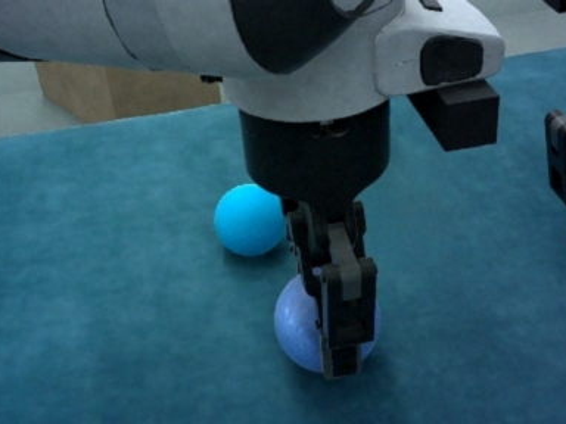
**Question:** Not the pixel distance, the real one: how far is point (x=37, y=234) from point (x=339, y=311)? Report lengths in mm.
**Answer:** 321 millimeters

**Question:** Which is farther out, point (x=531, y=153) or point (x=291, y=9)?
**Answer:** point (x=531, y=153)

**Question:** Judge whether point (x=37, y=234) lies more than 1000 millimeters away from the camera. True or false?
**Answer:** false

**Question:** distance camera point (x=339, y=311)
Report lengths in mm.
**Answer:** 418 millimeters

